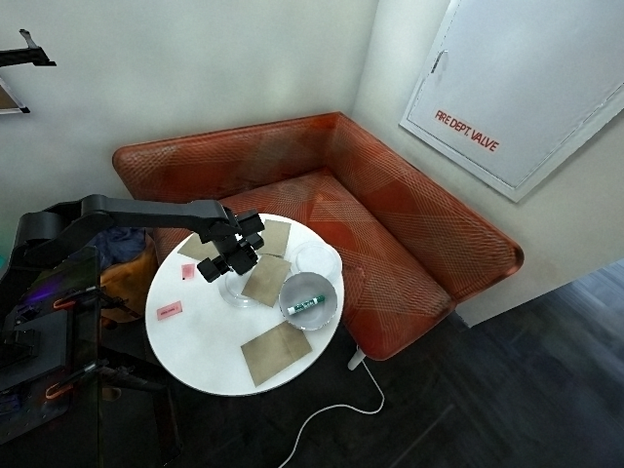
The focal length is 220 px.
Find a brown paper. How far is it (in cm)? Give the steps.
Location: (258, 288)
Edges: (256, 301), (275, 257)
Size in the image = sqrt((275 - 256)^2 + (301 - 257)^2) = 48 px
True size ≈ 16.1 cm
Distance from the camera = focal length * true size / size in the image = 220 * 16.1 / 48 = 73.8 cm
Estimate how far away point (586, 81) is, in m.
0.68
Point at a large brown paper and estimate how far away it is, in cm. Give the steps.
Location: (268, 364)
Edges: (264, 333), (285, 369)
Size in the image = sqrt((285 - 264)^2 + (369 - 333)^2) = 42 px
True size ≈ 10.8 cm
Distance from the camera = focal length * true size / size in the image = 220 * 10.8 / 42 = 56.6 cm
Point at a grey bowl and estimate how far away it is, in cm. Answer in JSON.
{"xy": [309, 287], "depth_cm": 71.9}
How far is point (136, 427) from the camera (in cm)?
99.1
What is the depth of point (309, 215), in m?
1.29
